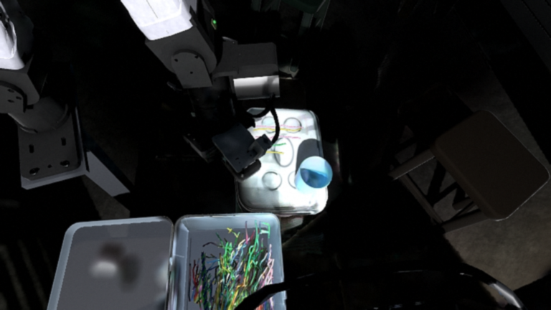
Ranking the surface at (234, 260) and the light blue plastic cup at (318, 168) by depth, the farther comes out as the light blue plastic cup at (318, 168).
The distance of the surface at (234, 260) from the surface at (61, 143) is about 0.349 m.
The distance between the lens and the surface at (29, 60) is 0.311 m.
